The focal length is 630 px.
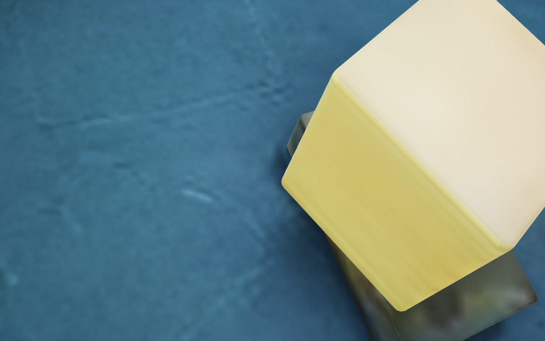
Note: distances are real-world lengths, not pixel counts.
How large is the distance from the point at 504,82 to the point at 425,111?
0.029m

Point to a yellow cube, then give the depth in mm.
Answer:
(429, 186), 178 mm

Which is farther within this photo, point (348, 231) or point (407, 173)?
point (348, 231)

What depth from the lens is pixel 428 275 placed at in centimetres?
20.8

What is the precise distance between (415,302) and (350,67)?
3.75 inches

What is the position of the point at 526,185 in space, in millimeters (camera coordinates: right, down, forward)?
(72, 4, 177)

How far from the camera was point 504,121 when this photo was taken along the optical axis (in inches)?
7.28

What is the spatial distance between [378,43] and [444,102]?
26mm

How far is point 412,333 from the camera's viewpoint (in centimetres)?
24.1

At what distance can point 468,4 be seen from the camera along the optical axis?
0.201m

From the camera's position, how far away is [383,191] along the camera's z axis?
0.198 m

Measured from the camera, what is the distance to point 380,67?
18.5cm

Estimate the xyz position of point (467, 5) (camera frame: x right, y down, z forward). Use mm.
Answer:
(63, -53, 201)

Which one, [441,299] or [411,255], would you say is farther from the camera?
[441,299]

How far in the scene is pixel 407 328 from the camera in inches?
9.51

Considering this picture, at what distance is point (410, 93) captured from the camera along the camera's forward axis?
0.183 metres

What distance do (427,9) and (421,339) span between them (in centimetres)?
12.4

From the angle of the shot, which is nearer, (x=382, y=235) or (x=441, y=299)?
(x=382, y=235)
